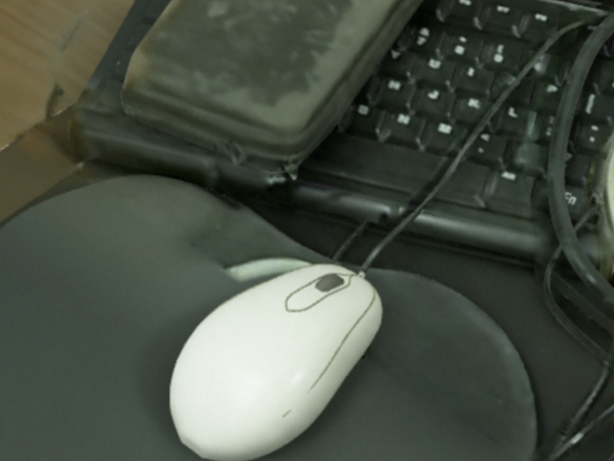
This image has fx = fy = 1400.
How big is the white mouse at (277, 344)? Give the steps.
Physical size ≈ 9.4 cm
Edges: (196, 452), (337, 265)
Size in the image = √((337 - 196)² + (452 - 265)²) = 234 px
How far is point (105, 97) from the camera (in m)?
0.626
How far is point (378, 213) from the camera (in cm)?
60.5
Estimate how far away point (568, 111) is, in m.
0.620
